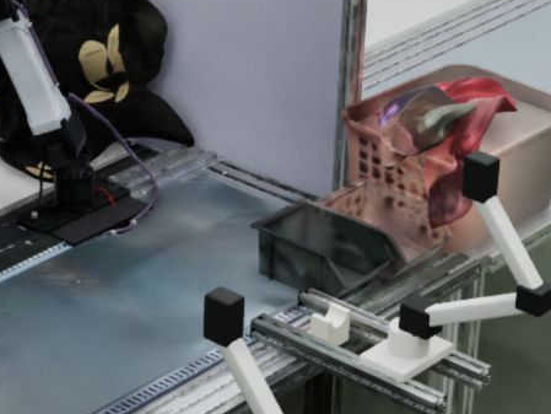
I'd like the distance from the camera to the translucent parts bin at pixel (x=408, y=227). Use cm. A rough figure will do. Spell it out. three hundred eighty-one centimetres
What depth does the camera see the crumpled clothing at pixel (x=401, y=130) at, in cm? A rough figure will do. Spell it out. three hundred seventy-four centimetres
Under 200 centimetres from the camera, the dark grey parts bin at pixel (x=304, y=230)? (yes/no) no
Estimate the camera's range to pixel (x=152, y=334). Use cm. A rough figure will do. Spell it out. three hundred fifty-four centimetres
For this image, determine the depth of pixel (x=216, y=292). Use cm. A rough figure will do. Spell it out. two hundred eighty-eight centimetres
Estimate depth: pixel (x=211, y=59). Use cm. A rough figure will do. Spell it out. four hundred three centimetres
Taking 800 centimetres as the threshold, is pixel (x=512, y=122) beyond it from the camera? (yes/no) no
